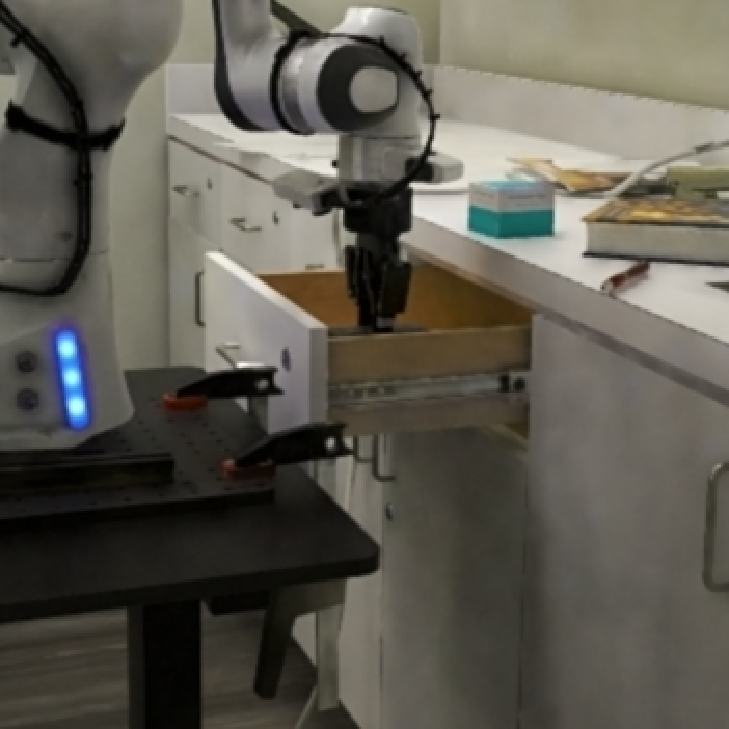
I'd like the distance from the camera to the point at x=376, y=167. Roughly is fine.
5 ft
I'd like the distance from the camera to the point at x=422, y=275. Roughly is fine.
7 ft
I'd like the distance from the camera to the blue book at x=709, y=225. Roughly is fine.
5 ft
I'd like the distance from the camera to the point at x=281, y=171. Roughly is fine.
8 ft
